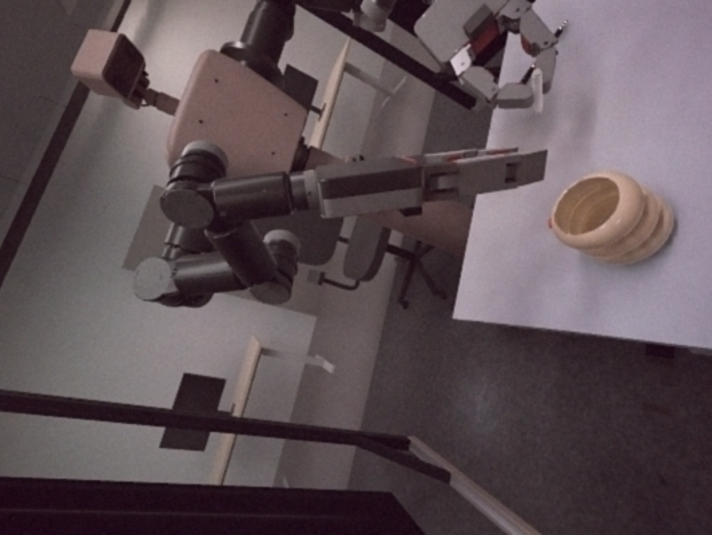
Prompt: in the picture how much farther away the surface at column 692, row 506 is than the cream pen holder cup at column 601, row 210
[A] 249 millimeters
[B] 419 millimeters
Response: A

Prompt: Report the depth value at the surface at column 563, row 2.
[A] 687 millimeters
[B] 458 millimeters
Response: A

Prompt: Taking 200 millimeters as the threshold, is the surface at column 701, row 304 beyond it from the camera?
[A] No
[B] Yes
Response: B

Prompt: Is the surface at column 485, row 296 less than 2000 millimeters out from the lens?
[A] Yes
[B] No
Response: A

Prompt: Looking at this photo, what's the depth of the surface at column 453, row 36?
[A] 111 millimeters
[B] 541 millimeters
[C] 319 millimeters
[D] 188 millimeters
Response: B

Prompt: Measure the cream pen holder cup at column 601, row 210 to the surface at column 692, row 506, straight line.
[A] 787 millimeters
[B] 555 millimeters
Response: A

